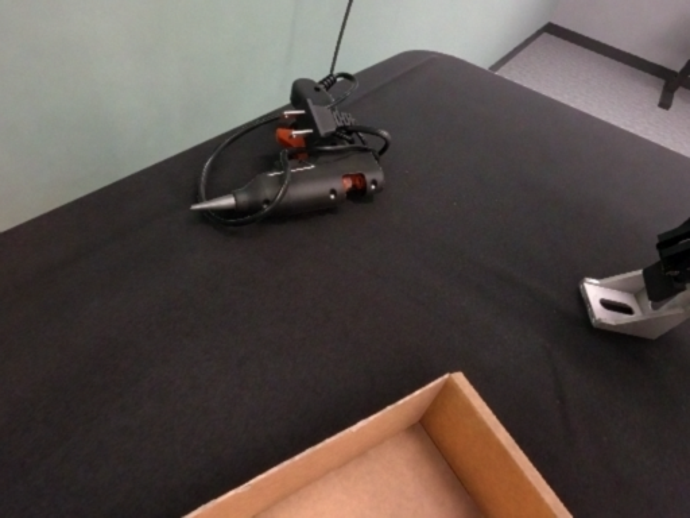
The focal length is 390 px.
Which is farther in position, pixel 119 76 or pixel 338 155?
pixel 119 76

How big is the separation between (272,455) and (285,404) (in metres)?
0.02

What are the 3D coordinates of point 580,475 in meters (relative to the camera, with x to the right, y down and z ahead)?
(0.107, 0.098, 0.178)

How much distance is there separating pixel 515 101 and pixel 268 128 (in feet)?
0.95

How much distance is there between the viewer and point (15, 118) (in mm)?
448

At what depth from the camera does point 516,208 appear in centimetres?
30.7

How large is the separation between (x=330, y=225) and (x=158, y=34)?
46.8 centimetres

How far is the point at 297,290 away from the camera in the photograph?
0.22 m

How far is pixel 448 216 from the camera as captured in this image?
0.28 metres

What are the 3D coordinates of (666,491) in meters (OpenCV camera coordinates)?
(0.148, 0.107, 0.181)

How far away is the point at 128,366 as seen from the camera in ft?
0.57

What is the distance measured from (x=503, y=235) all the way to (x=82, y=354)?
0.26 metres

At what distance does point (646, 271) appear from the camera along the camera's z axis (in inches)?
8.86

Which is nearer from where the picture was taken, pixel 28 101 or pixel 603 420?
pixel 603 420

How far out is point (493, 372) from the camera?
20.6 centimetres

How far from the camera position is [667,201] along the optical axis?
1.166ft

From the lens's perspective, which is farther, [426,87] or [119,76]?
[119,76]
